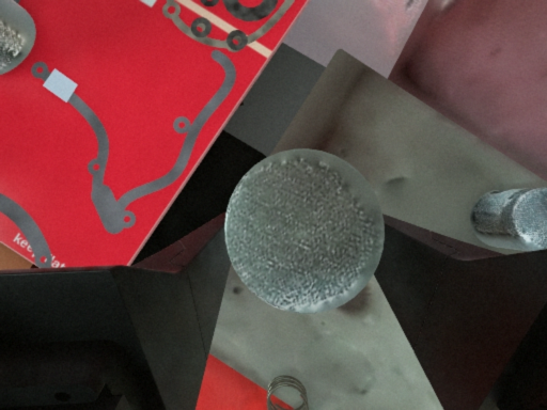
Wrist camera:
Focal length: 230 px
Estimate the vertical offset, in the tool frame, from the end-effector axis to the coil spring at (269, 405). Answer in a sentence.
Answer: Looking through the wrist camera, the vertical separation between the gripper's forward line and the coil spring is 235mm down.
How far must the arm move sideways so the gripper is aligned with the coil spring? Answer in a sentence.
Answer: Centering the tool tip on the coil spring calls for a sideways translation of 11mm left.
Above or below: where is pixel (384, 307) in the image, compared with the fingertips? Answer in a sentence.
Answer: In the image, pixel (384, 307) is below the fingertips.
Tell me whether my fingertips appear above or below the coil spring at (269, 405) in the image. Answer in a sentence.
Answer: In the image, the fingertips are above the coil spring at (269, 405).
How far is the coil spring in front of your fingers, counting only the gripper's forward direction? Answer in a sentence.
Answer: The approach depth from the fingertips to the coil spring is about 35mm.
